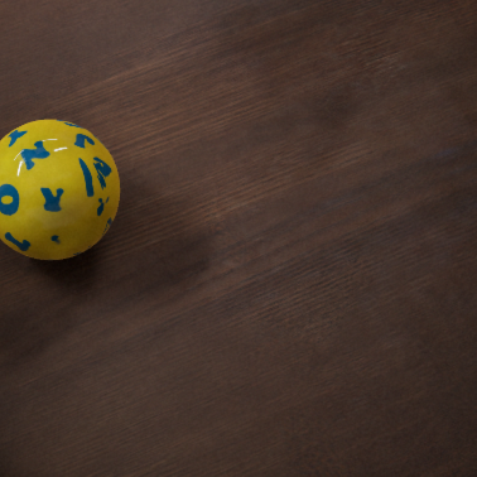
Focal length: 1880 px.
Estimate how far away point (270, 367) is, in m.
0.862
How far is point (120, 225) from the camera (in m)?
0.902
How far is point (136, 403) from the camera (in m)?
0.855
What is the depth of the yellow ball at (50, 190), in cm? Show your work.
Physical span ≈ 6.4 cm
Edges: (50, 120), (50, 259)
Apparent span = 259 - 120 = 139 px
Distance from the camera = focal length * physical span / apparent span = 1880 * 6.4 / 139 = 86.6 cm
